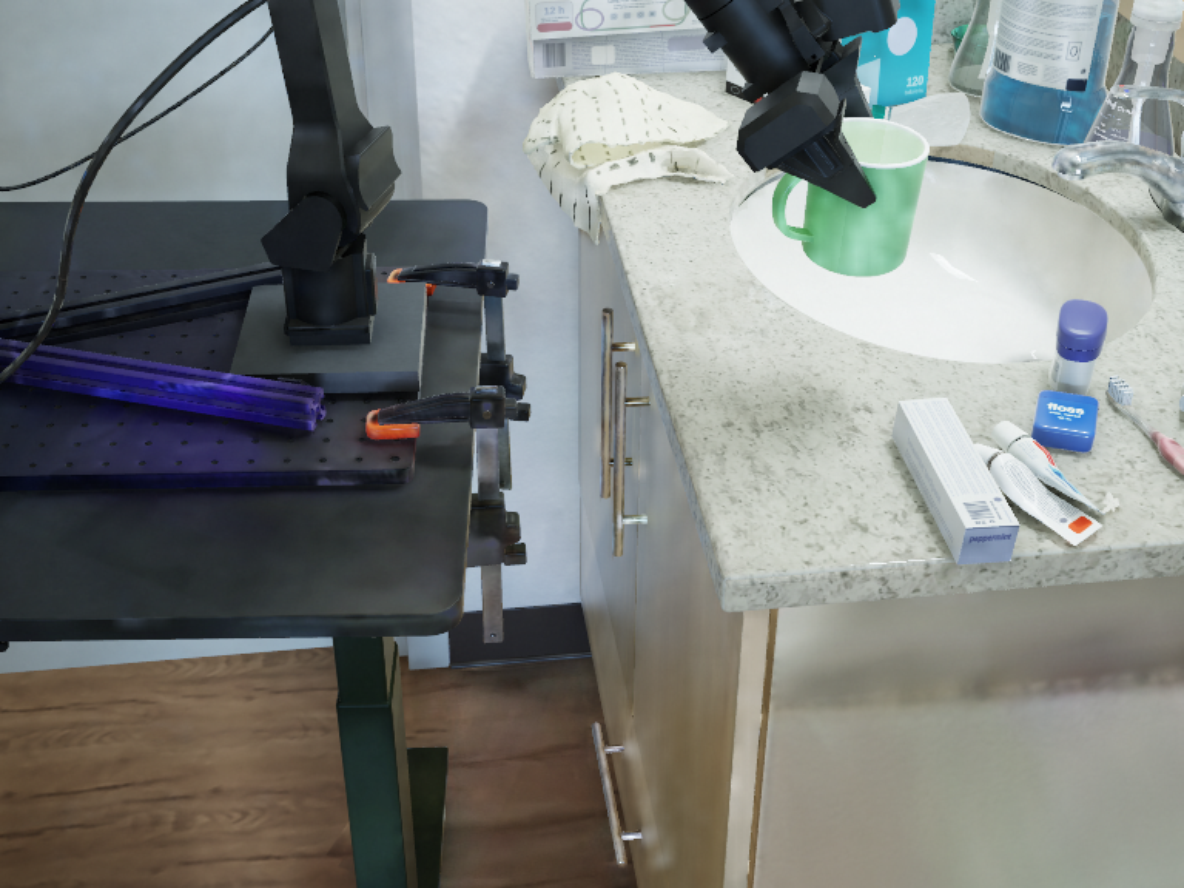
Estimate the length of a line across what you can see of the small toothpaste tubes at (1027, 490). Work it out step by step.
Real size ~ 8.4 cm
Edge pixels: (989, 460), (1086, 536)
Size in the image = sqrt((1086 - 989)**2 + (536 - 460)**2) = 123 px
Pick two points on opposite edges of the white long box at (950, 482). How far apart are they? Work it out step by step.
Real size ~ 4.5 cm
Edge pixels: (923, 498), (984, 464)
Size in the image = sqrt((984 - 923)**2 + (498 - 464)**2) = 70 px
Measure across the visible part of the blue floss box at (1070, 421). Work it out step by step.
Real size ~ 4.1 cm
Edge pixels: (1034, 416), (1096, 426)
Size in the image = sqrt((1096 - 1034)**2 + (426 - 416)**2) = 63 px
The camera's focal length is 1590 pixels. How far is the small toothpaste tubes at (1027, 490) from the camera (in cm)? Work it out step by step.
Distance from the camera = focal length * real size / size in the image = 1590 * 8.4 / 123 = 108.6 cm
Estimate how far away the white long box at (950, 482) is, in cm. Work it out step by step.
Distance from the camera = focal length * real size / size in the image = 1590 * 4.5 / 70 = 102.2 cm
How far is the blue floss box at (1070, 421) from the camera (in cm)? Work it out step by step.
Distance from the camera = focal length * real size / size in the image = 1590 * 4.1 / 63 = 103.5 cm
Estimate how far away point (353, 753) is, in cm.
145.6
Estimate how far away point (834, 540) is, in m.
1.000
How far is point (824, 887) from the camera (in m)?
1.188
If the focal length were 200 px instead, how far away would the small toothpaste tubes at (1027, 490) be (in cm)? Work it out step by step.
Distance from the camera = focal length * real size / size in the image = 200 * 8.4 / 123 = 13.7 cm
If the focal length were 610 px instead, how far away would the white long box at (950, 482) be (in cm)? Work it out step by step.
Distance from the camera = focal length * real size / size in the image = 610 * 4.5 / 70 = 39.2 cm
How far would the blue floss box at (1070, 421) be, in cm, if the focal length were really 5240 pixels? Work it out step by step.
Distance from the camera = focal length * real size / size in the image = 5240 * 4.1 / 63 = 341.0 cm
